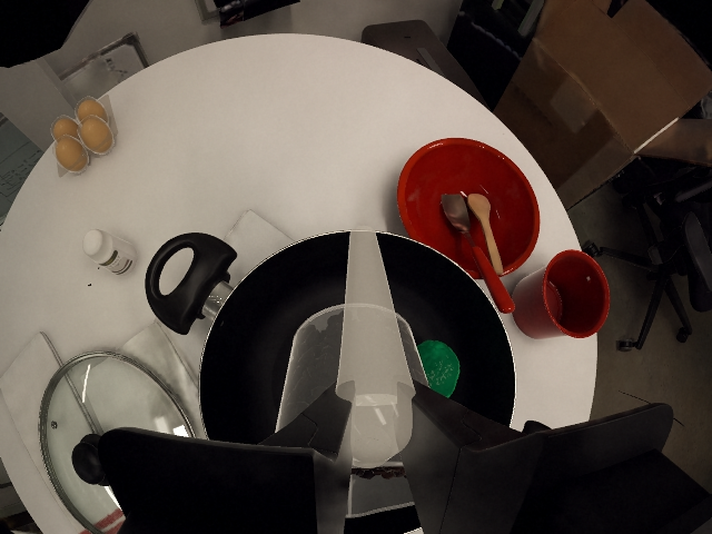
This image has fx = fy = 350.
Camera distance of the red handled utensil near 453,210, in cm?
38.7 cm
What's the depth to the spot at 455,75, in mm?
874 mm
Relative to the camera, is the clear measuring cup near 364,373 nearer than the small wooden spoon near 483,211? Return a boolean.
true
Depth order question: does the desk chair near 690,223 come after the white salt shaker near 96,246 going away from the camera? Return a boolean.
true
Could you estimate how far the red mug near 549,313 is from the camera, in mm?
288 mm
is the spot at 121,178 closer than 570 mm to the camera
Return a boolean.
true
